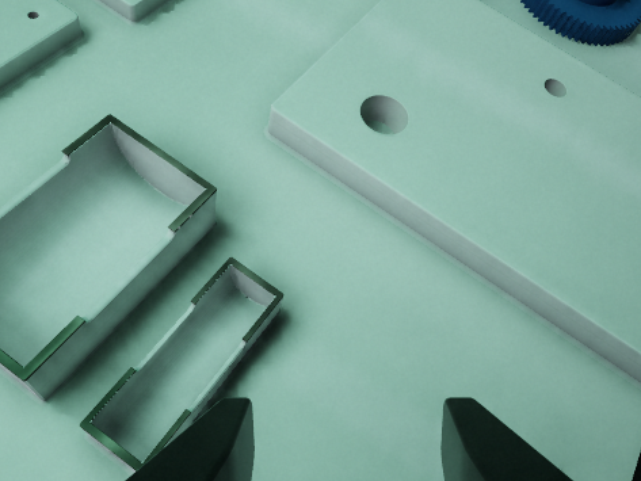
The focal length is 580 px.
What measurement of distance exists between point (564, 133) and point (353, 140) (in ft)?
0.263

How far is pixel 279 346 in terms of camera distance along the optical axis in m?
0.166

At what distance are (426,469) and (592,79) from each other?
6.35 inches

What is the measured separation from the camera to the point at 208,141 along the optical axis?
0.194 m

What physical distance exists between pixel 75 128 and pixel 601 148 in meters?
0.180

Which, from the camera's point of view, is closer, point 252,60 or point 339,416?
point 339,416

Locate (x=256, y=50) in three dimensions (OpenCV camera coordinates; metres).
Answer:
(-0.024, -0.071, 0.217)

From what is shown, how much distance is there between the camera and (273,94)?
208mm

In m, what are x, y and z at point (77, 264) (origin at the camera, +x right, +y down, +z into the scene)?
(-0.068, 0.007, 0.166)

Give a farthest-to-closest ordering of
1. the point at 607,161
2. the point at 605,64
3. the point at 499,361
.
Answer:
the point at 605,64 → the point at 607,161 → the point at 499,361

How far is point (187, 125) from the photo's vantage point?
0.195 m

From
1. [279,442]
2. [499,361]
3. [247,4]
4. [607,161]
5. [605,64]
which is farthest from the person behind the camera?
[605,64]

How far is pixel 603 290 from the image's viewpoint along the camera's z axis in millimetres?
178

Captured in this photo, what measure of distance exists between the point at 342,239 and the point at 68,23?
0.382ft

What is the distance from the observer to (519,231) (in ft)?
0.599

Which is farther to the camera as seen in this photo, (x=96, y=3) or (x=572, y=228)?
(x=96, y=3)

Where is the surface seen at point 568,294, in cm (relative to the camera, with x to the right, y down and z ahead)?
(7.5, 1.6, 17.5)

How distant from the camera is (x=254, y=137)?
198 mm

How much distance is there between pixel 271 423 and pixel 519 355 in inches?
3.06

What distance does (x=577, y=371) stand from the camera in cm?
17.9

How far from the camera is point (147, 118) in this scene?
0.194 metres

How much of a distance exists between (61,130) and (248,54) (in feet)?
0.232

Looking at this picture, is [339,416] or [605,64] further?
[605,64]
